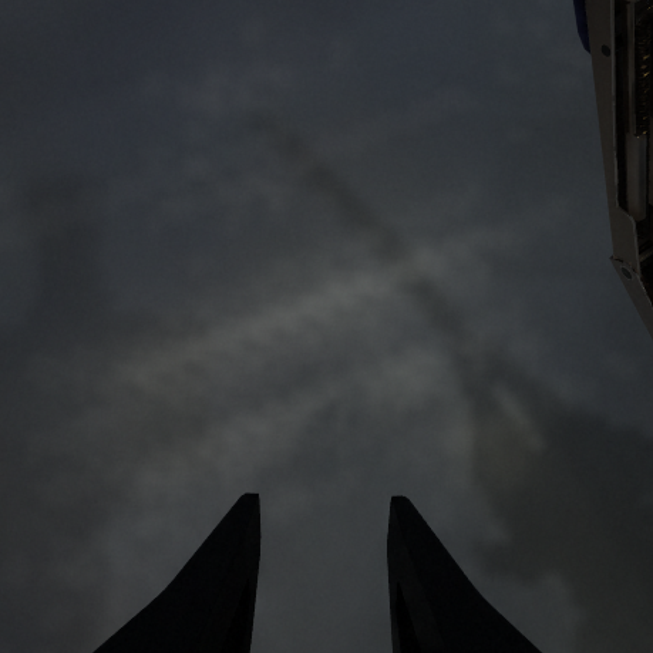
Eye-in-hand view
the depth at the spot at (605, 397)?

About 30.7 centimeters.

How far is the spot at (374, 414) from where the picture was taken?

About 30.8 centimeters.

What is the direct line distance between the spot at (534, 367) and the spot at (400, 110)?

About 16.8 centimeters.

How far from the spot at (108, 335) is the spot at (4, 12)?

About 20.3 centimeters.

Distance, the spot at (605, 397) to the spot at (290, 569)?

About 19.8 centimeters.

Give me the depth of the spot at (4, 12).

About 32.1 centimeters.

How far away from the viewer does the spot at (290, 569) sit?

About 30.5 centimeters.

Estimate how far from the lens the spot at (400, 110) is.

About 31.6 centimeters.

